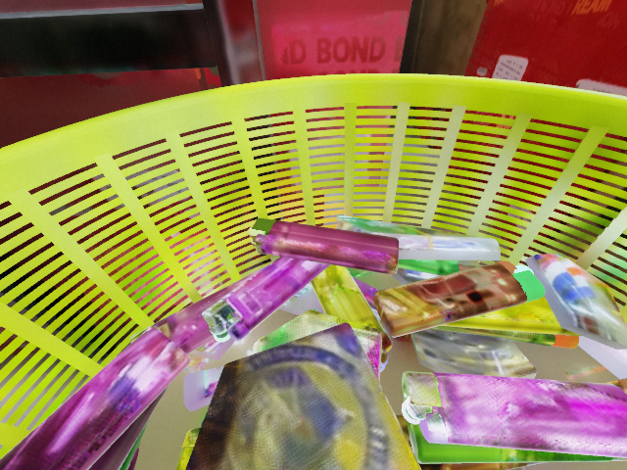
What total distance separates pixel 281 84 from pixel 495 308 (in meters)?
0.146

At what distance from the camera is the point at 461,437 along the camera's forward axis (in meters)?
0.092

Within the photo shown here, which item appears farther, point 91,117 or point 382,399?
point 91,117

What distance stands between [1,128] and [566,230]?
469mm

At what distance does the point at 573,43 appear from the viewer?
0.496m

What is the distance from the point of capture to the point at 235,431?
88 mm

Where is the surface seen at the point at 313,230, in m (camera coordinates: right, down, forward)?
(0.000, -0.002, 0.145)

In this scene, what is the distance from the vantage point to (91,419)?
0.087m

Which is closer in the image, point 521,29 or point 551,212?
point 551,212

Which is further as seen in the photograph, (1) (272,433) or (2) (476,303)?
(2) (476,303)

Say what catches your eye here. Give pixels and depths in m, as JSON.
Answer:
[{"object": "brown lighter", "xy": [404, 314], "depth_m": 0.120}, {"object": "purple lighter", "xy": [272, 294], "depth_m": 0.132}, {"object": "yellow-green plastic basket", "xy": [410, 89], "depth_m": 0.146}]

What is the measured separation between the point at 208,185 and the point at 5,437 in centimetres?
12.3

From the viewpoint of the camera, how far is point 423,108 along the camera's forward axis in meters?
1.063

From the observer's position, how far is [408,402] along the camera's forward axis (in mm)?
98

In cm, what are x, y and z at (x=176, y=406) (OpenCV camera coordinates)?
(-6.1, 7.7, 12.5)

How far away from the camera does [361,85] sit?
145 mm

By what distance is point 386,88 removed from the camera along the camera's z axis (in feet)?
0.480

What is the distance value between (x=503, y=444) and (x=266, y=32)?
29.5 centimetres
